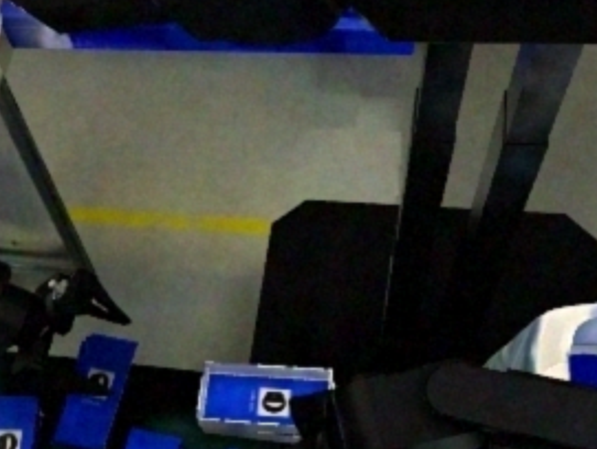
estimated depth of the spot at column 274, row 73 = 216 centimeters
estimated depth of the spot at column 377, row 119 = 205 centimeters
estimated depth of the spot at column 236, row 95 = 212 centimeters
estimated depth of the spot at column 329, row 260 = 155 centimeters
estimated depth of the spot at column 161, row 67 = 219 centimeters
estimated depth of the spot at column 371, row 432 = 57 centimeters
